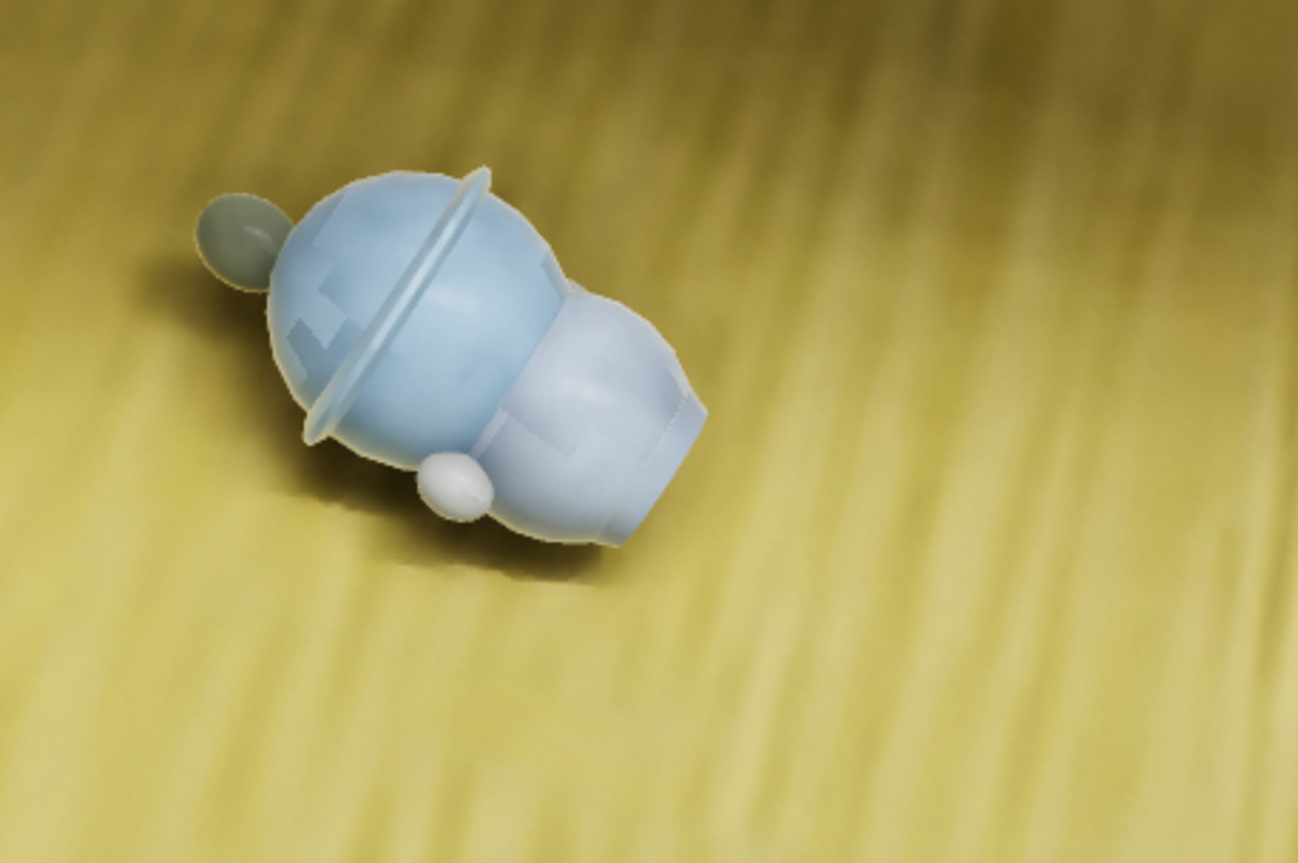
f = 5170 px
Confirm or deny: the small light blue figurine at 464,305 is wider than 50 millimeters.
nope
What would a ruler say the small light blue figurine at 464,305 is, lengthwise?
Estimated 31 millimeters.
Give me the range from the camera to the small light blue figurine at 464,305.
349 millimeters, roughly.
